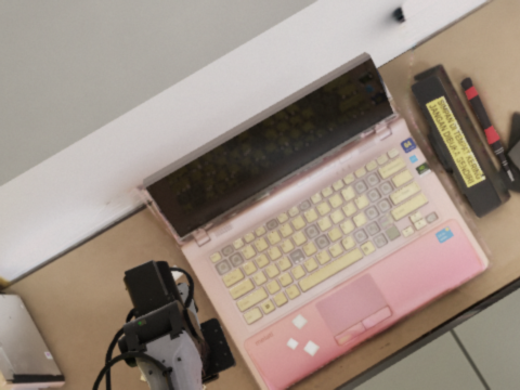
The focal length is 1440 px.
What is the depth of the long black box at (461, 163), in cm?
200.1
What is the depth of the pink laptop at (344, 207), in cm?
191.4
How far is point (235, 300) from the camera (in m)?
1.897
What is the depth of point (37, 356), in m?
1.885
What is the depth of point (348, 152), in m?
1.931
